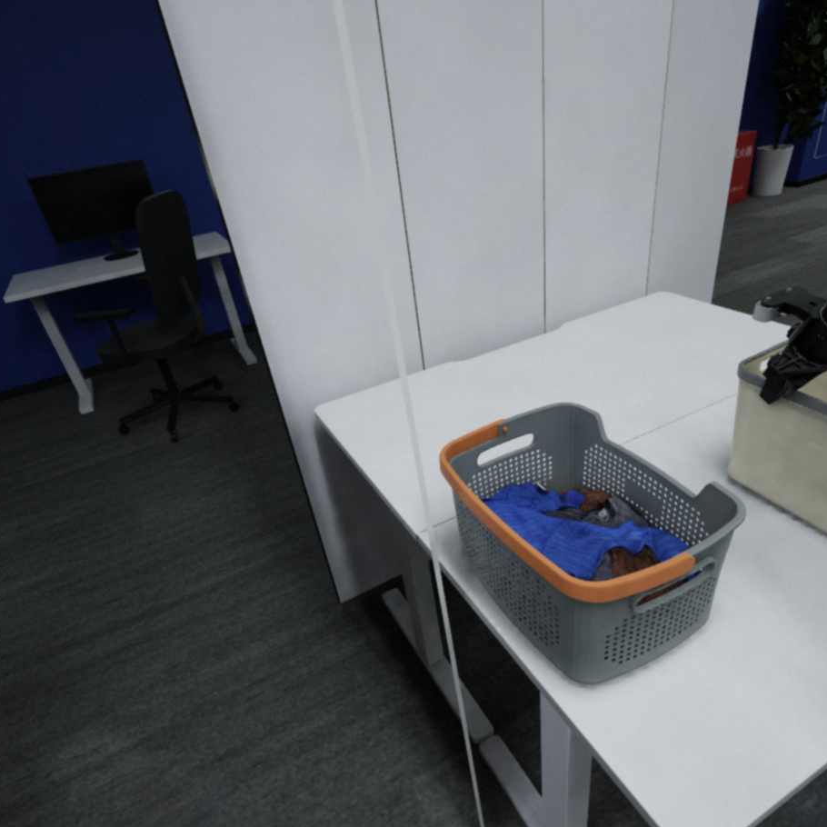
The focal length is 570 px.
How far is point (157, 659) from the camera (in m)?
1.803
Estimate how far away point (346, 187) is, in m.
1.292
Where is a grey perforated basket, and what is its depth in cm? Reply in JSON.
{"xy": [579, 622], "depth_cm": 65.2}
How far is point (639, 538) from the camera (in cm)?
79.9
